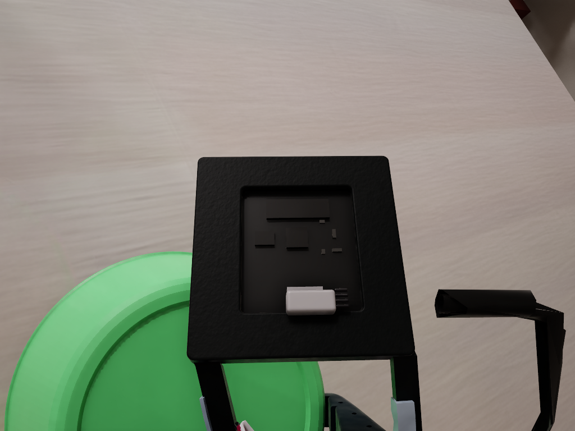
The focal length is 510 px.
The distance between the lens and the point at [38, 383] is 15.7 cm.
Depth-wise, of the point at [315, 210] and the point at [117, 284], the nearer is the point at [315, 210].
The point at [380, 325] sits 10.8 cm from the camera.
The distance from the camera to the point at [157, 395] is 15.5 cm.
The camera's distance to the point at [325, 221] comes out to 12.1 cm.
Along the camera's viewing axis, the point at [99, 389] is 14.9 cm out.
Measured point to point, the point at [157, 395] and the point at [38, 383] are 3.7 cm apart.
